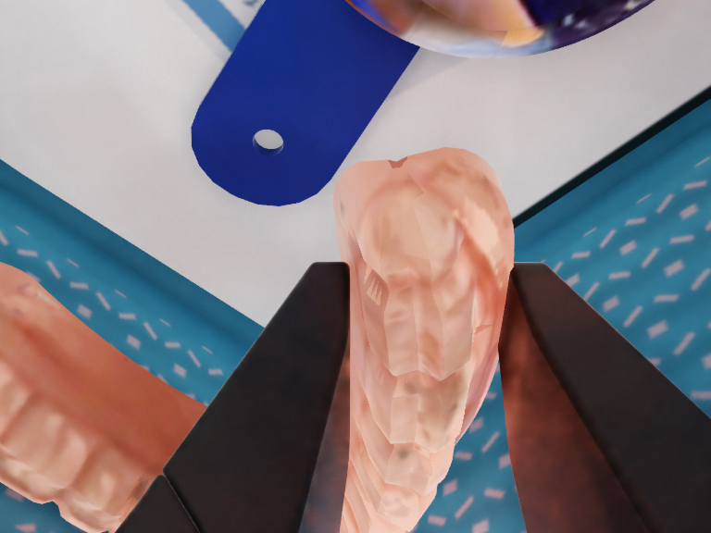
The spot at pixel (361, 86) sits 11.5 centimeters from the camera.
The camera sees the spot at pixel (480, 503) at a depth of 11.1 centimeters.
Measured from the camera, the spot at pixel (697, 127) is 12.0 centimeters away.
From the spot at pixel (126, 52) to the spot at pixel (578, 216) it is 7.5 centimeters.
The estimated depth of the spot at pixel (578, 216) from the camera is 13.0 centimeters.
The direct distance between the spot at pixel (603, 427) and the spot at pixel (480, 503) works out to 5.5 centimeters.
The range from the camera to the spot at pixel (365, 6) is 8.7 centimeters.
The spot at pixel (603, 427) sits 6.0 centimeters from the camera.
